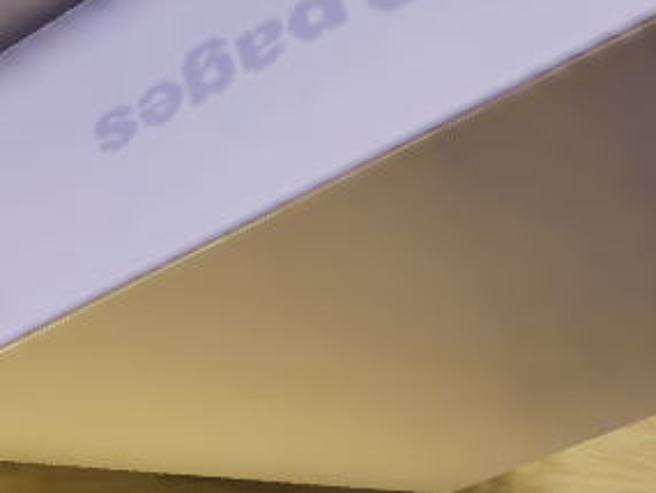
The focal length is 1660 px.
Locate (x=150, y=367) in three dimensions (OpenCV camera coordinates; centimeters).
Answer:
(-2.1, 1.5, 20.0)

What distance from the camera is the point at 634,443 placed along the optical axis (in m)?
0.429

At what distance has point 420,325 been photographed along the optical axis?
21.4 cm

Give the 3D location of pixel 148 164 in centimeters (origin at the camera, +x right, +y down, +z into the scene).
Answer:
(-1.9, -0.8, 17.1)

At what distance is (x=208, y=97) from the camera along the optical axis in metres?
0.168

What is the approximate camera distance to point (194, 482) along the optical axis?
0.258 meters

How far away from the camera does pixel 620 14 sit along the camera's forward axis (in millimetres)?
146

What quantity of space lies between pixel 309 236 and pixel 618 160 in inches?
1.31

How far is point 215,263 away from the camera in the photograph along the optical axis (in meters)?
0.172

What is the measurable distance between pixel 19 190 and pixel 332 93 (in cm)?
4.0

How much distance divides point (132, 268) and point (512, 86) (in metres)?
0.045

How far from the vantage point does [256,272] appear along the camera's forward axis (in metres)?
0.178

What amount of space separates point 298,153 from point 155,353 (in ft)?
0.144

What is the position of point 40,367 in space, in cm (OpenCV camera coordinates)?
(-3.3, 1.4, 18.8)

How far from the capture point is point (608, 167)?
178 millimetres

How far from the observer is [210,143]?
0.167m
